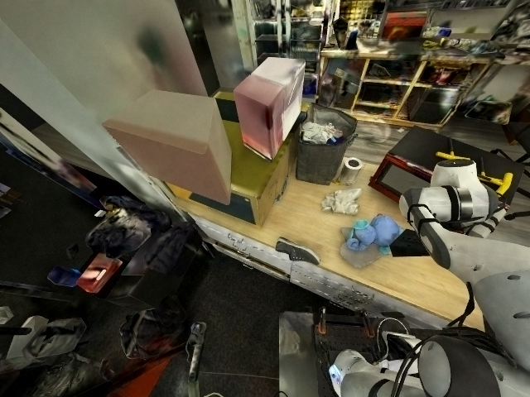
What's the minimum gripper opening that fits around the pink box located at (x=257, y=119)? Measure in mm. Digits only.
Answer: 208
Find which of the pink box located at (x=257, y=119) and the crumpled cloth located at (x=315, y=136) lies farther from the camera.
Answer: crumpled cloth
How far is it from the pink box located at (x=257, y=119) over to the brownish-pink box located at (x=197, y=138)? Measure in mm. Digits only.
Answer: 283
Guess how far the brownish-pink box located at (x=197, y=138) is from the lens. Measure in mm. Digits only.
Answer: 581
